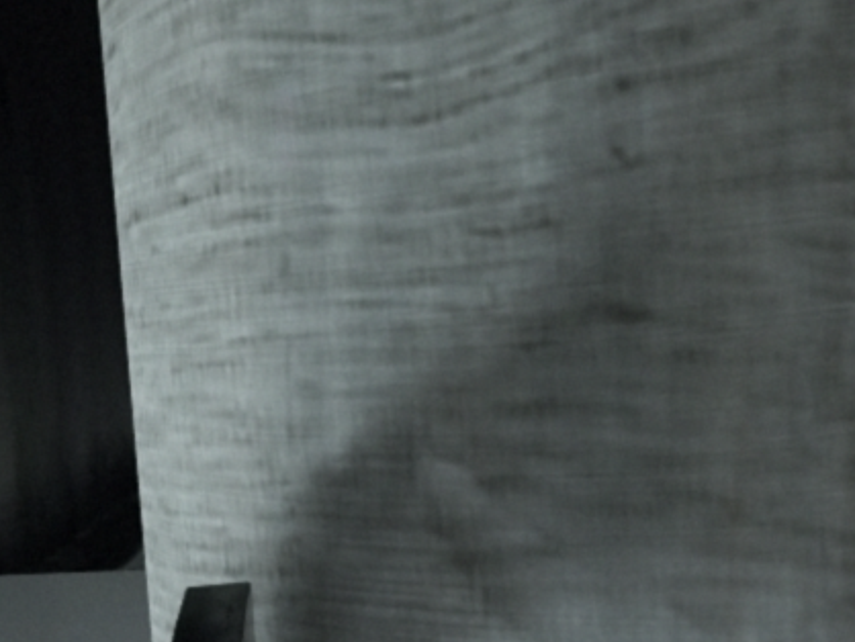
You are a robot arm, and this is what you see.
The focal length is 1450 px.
Prompt: If the hand keeps moving straight where it points, how far until the fingertips are level with the spot at pixel [156, 526]?
Response: I'd say 2.1 centimetres.

Prompt: Relative to my fingertips, how far to the side is the spot at pixel [156, 526]?
Response: 5.7 centimetres to the left, approximately.

